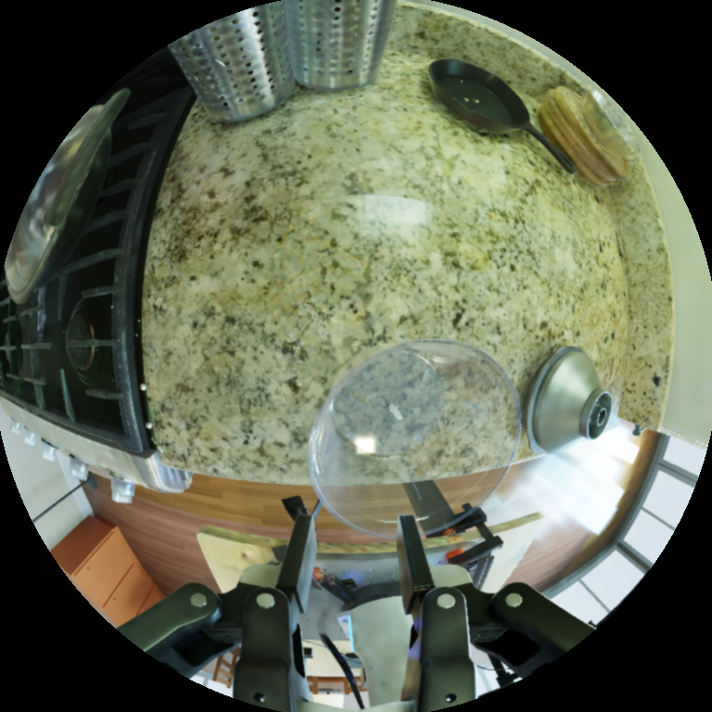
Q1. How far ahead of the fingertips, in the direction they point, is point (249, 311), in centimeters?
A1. approximately 14.0 centimeters

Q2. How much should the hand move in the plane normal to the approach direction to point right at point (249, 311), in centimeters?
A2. left by 9.8 centimeters and up by 9.9 centimeters

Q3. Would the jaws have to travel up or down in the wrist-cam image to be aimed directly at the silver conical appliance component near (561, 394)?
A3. up

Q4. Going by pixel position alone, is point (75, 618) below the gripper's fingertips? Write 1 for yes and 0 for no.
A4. 1

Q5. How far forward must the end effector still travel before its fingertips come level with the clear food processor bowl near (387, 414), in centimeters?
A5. approximately 14.6 centimeters

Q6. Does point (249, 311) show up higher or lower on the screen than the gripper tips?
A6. higher

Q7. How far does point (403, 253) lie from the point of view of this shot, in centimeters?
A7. approximately 22.0 centimeters

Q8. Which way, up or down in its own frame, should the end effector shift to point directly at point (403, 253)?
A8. up

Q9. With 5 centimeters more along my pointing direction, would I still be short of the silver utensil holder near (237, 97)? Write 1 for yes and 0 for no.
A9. 1

